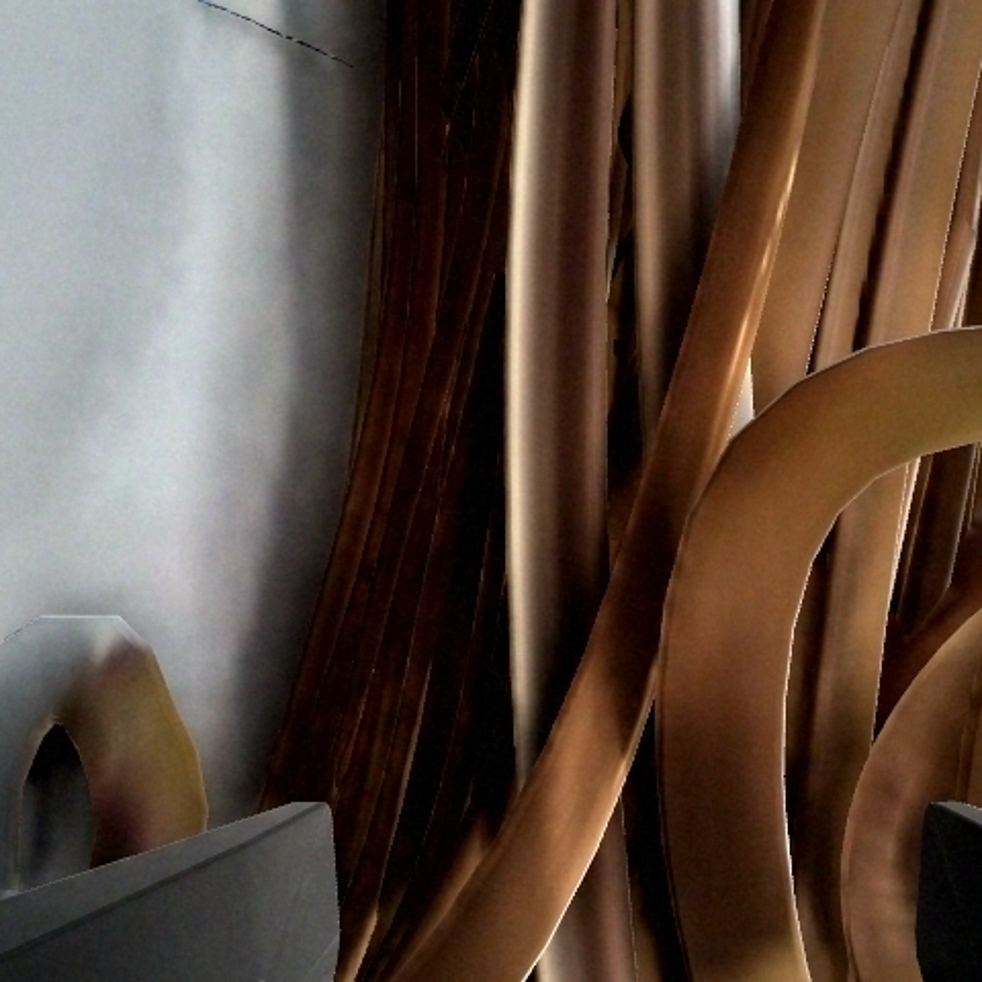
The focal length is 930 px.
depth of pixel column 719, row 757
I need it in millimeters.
137 mm from the camera.
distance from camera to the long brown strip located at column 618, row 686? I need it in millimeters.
Depth: 148 mm.
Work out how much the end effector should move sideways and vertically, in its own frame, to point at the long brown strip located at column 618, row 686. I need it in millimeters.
Move the gripper 1 mm left and 13 mm down.
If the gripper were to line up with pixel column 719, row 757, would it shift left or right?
Pixel column 719, row 757? right.
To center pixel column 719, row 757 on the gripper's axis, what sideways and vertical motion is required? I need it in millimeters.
The alignment correction needed for pixel column 719, row 757 in the gripper's own frame is 14 mm right and 19 mm down.
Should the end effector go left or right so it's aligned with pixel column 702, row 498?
Right.
